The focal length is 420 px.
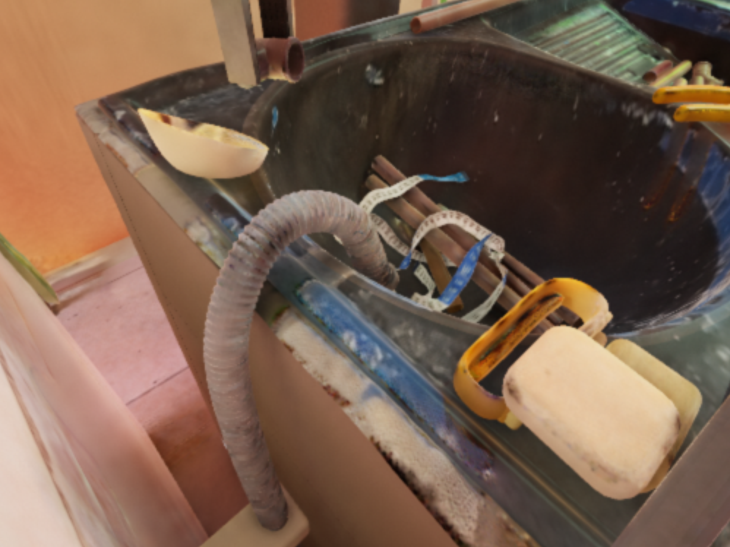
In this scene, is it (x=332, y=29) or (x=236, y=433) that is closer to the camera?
(x=236, y=433)

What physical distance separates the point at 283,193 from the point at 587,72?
403 mm

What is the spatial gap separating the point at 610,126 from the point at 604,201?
0.09 meters

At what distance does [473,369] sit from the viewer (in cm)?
22.2

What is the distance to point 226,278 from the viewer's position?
221 millimetres

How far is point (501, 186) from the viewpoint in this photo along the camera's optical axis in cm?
60.7

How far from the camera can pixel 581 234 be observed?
539mm

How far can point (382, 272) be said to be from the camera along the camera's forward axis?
0.996 ft

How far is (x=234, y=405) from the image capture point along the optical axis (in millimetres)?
251

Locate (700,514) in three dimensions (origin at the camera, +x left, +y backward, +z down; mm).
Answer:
(-90, -120, 65)

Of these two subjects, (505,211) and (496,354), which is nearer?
(496,354)

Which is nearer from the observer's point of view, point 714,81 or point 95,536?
point 95,536

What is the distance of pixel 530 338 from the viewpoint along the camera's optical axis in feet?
0.83

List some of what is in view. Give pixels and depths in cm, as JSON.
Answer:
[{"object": "grey ribbed hose", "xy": [245, 457], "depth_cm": 27.8}, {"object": "cream soap bar", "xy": [604, 402], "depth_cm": 18.5}, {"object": "oval soap dish", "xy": [208, 161], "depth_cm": 28.4}]

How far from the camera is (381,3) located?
2.284 feet

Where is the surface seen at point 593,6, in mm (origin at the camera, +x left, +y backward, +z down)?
(-433, -813, -510)

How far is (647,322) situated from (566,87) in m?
0.32

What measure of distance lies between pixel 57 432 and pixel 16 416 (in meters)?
0.07
